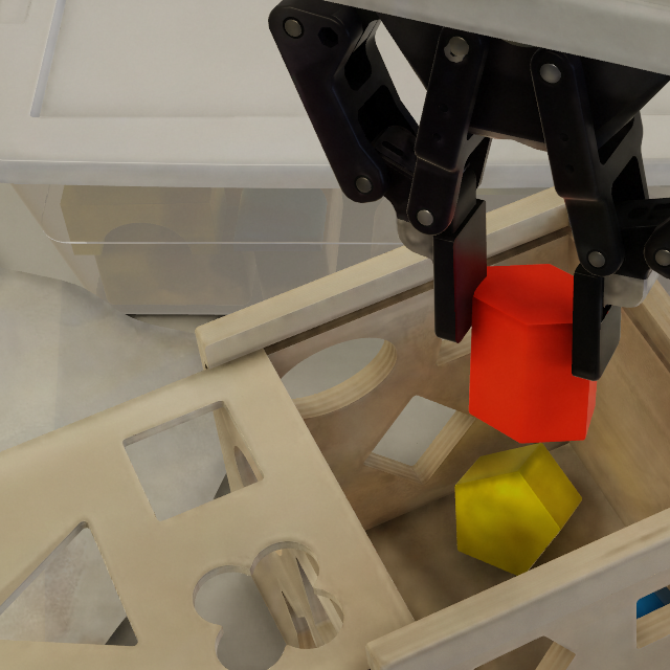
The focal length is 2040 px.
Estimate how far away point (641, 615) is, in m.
0.694
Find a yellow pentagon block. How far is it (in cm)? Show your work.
Location: (514, 509)
Edges: (469, 555), (550, 455)
Size in the image = √((550 − 469)² + (555 − 455)²) = 129 px
Real size ≈ 4.6 cm
Distance from the camera = focal length × real size / size in the image = 2040 × 4.6 / 129 = 72.7 cm
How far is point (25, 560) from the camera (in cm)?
60.7
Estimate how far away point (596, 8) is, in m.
0.377
